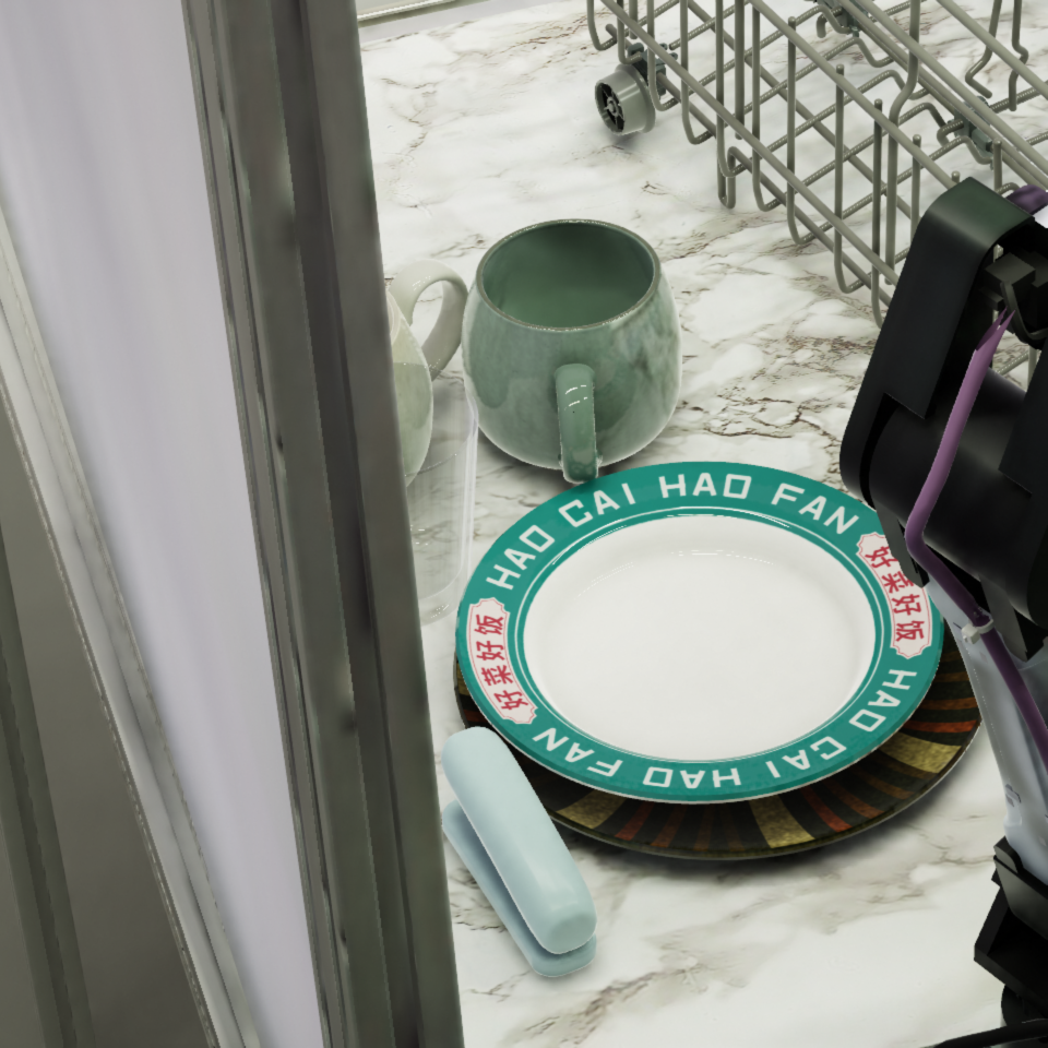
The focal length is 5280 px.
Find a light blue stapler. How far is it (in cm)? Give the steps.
Location: (507, 873)
Endpoints: (447, 740), (580, 968)
Apparent size = √((580 − 447)² + (968 − 740)²) = 264 px
Real size ≈ 10.9 cm
Distance from the camera = focal length × real size / apparent size = 5280 × 10.9 / 264 = 218.0 cm
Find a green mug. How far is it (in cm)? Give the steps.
Location: (586, 401)
Endpoints: (460, 350), (682, 350)
Apparent size = 682 − 460 = 222 px
Real size ≈ 9.8 cm
Distance from the camera = focal length × real size / apparent size = 5280 × 9.8 / 222 = 233.1 cm
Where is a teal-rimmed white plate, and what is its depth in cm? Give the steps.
Location: (782, 683)
Endpoints: (455, 632), (944, 632)
Apparent size = 944 − 455 = 489 px
Real size ≈ 20.5 cm
Distance from the camera = focal length × real size / apparent size = 5280 × 20.5 / 489 = 221.3 cm
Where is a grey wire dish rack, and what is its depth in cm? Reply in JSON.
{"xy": [636, 105], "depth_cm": 249.3}
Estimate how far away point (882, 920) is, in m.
2.14
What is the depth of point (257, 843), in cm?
195.8
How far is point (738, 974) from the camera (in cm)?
212.8
